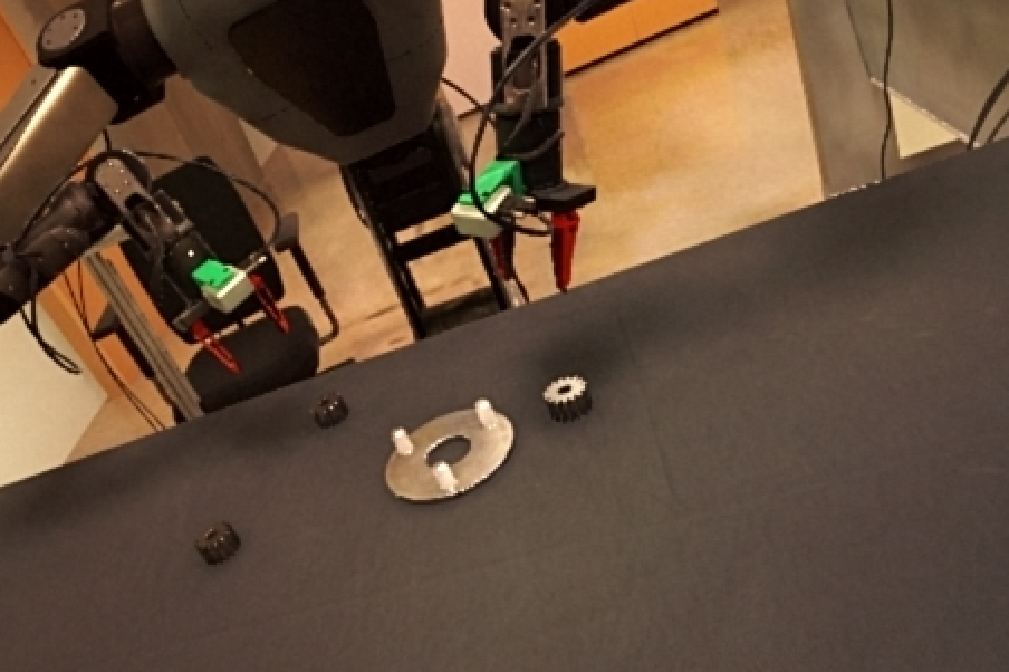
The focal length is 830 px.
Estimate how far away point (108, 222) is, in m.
0.876
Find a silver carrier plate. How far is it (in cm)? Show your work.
Pixel: (411, 487)
Opposite edges: (386, 477), (515, 434)
Apparent size = sqrt((515 - 386)^2 + (477 - 434)^2) = 136 px
Actual size: about 13.7 cm
Depth = focal length * actual size / apparent size = 830 * 13.7 / 136 = 83.6 cm
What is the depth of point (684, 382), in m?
0.774
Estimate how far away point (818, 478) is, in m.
0.617
